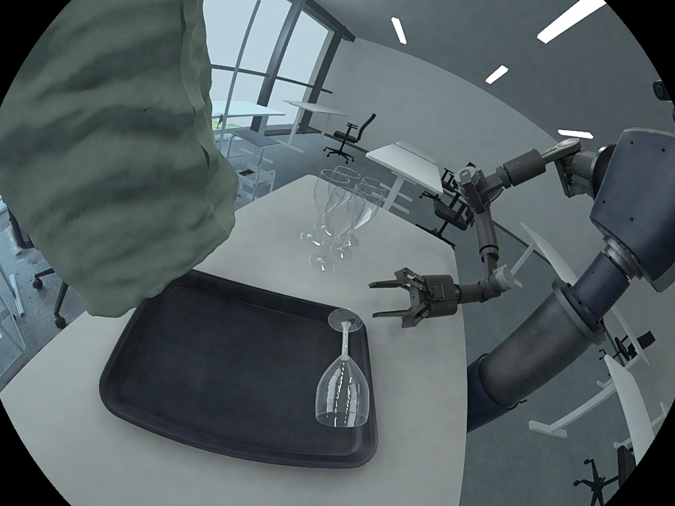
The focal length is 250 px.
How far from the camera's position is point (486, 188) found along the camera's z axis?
663 millimetres

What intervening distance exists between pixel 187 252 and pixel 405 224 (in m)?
0.946

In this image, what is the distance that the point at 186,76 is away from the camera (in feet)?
0.314

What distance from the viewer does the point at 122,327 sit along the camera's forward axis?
299 mm

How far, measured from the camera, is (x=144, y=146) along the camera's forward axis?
0.098 metres

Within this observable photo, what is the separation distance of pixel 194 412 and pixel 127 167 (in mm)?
323

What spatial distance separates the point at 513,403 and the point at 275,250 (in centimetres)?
69.9

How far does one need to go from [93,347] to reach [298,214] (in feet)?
2.130

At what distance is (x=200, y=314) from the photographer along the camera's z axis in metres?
0.387

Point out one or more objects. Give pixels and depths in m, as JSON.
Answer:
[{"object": "clear wine glass", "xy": [344, 380], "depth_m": 0.315}]

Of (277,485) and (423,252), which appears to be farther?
(423,252)

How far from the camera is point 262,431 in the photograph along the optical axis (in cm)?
27.9

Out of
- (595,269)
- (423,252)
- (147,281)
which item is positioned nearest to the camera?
(147,281)

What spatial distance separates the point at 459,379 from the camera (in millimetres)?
470

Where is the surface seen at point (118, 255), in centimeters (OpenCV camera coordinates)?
(-14.2, 0.2, 12.1)

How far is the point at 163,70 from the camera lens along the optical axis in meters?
0.081

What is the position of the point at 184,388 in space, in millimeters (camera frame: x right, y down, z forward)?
(-219, 194, 280)

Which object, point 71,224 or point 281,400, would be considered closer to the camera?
point 71,224
